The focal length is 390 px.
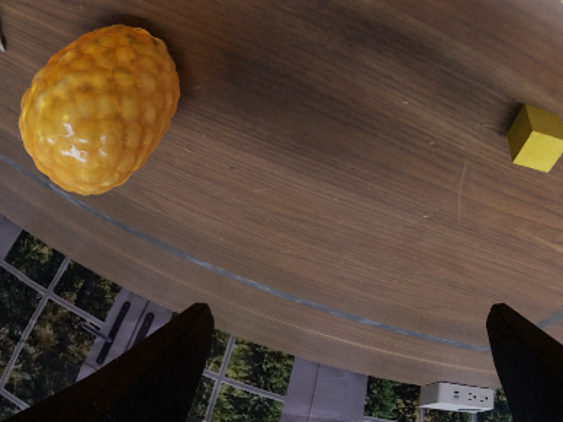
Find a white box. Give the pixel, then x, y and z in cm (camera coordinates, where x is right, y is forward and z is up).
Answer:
[454,392], at (30.9, 63.7, -36.3)

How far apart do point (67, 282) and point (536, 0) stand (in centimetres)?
75.7

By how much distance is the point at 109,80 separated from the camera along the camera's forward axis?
172 millimetres

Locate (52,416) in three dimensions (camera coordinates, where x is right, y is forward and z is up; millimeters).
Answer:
(-49, 65, -45)

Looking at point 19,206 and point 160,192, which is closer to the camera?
point 160,192

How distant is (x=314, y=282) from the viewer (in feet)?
1.334

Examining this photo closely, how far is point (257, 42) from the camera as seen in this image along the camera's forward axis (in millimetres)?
198

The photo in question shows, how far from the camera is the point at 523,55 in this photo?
0.154m

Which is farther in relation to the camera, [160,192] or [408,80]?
[160,192]

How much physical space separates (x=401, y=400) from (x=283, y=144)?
0.656 m

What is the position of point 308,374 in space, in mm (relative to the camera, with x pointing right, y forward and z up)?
(39, 678, -306)

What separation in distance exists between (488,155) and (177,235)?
0.319 metres

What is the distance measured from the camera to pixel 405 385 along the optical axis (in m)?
0.718

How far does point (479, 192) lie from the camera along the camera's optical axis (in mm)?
238

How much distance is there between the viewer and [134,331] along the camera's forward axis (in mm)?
628

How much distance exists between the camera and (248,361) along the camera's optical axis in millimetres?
662

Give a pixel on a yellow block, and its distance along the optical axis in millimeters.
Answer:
(530, 144), 167 millimeters

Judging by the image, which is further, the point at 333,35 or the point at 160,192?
the point at 160,192

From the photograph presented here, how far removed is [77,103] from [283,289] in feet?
1.073

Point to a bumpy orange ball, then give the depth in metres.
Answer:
(67, 102), 0.162 metres
